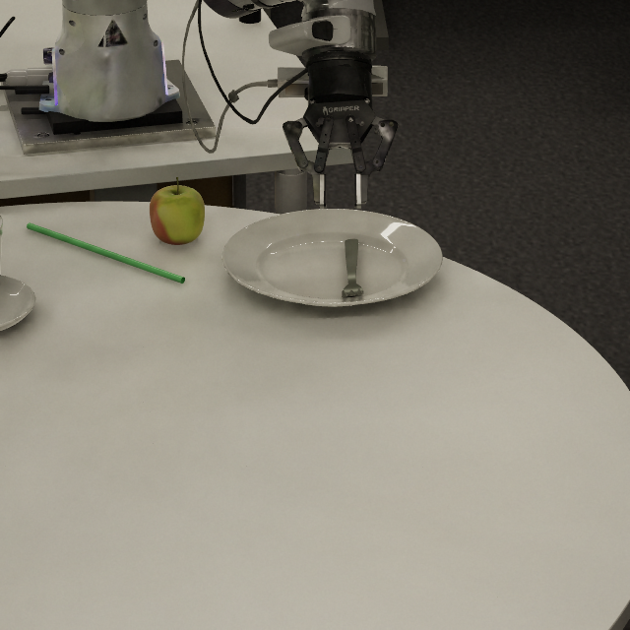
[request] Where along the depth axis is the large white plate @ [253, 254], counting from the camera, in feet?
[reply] I'd say 7.8 ft.
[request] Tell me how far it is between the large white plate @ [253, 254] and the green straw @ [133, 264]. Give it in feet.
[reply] Straight line: 0.5 ft.
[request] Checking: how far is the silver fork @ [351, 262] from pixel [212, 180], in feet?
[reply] It's about 1.7 ft.
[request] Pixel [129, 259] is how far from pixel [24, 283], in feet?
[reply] Best guess: 0.5 ft.
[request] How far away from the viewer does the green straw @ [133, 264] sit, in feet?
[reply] About 7.8 ft.
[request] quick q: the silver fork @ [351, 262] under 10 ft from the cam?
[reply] yes
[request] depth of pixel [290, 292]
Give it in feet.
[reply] About 7.6 ft from the camera.
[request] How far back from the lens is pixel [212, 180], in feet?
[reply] About 9.2 ft.
